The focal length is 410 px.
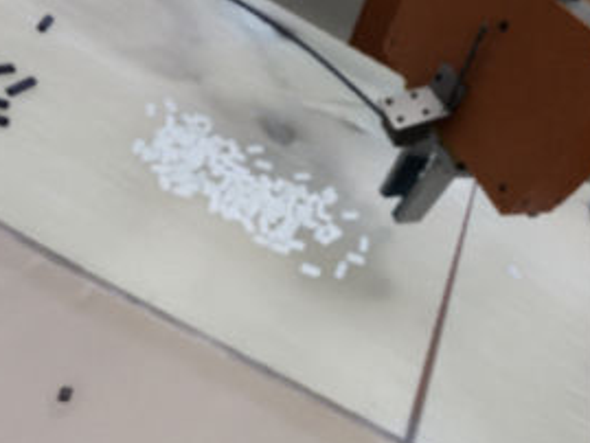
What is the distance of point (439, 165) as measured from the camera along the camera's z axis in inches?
9.67

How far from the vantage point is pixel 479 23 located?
195 mm

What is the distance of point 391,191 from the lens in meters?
0.303

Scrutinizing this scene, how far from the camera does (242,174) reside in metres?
0.320

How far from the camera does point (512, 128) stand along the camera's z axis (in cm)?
18.1

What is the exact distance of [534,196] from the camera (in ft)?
0.602

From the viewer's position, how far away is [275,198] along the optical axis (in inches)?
12.32

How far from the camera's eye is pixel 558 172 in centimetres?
17.1
